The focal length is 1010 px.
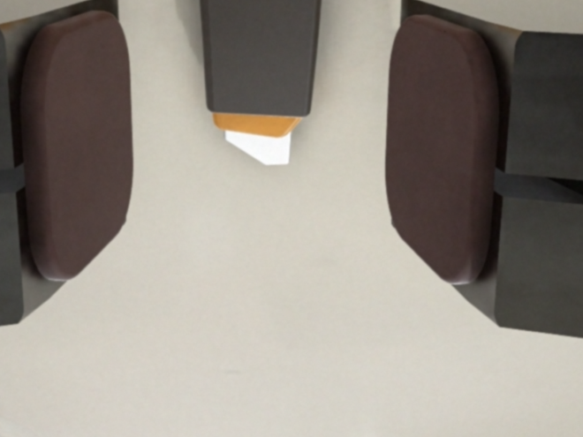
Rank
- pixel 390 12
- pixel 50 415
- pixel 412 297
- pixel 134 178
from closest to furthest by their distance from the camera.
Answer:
1. pixel 390 12
2. pixel 134 178
3. pixel 412 297
4. pixel 50 415

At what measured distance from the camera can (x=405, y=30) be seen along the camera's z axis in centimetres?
12.9

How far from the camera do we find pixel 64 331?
27.9 centimetres

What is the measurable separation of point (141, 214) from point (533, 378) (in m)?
0.146

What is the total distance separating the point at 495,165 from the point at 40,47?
0.166 feet

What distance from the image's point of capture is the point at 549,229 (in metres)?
0.108

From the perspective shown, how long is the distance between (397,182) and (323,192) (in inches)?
3.39

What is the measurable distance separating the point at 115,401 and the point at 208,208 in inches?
4.76

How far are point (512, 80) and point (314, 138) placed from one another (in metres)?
0.101

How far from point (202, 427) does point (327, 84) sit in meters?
0.188

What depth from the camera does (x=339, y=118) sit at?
0.198 m

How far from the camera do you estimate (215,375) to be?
30.7 cm

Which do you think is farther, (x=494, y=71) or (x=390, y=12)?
(x=390, y=12)

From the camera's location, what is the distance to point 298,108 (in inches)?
7.01

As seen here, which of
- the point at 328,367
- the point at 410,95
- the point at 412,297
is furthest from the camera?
the point at 328,367

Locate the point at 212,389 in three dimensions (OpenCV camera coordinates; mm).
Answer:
(-25, 53, 317)

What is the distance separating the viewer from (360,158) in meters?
0.210

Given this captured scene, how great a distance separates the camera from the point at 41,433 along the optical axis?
34.8 cm

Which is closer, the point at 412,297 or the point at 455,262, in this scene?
the point at 455,262

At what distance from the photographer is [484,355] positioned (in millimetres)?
297

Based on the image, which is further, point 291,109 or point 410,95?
point 291,109

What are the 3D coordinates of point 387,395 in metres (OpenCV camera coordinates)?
(0.030, 0.056, 0.323)

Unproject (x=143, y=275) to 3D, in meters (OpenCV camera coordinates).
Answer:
(-0.037, 0.014, 0.252)
